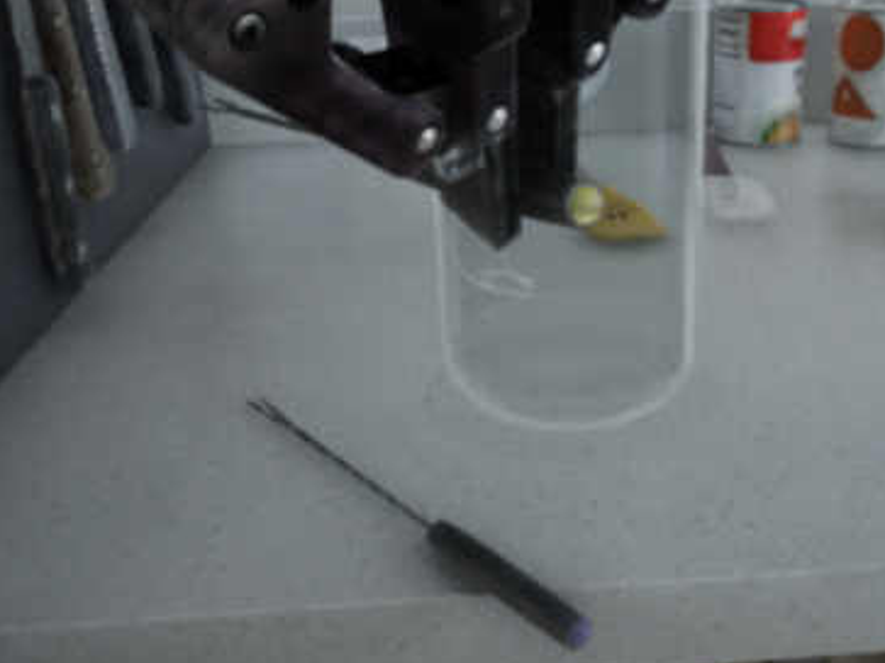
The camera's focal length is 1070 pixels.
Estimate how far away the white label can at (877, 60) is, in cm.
89.2
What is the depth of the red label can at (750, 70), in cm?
86.8
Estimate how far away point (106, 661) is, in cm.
35.4
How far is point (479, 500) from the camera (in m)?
0.410
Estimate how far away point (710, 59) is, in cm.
92.8
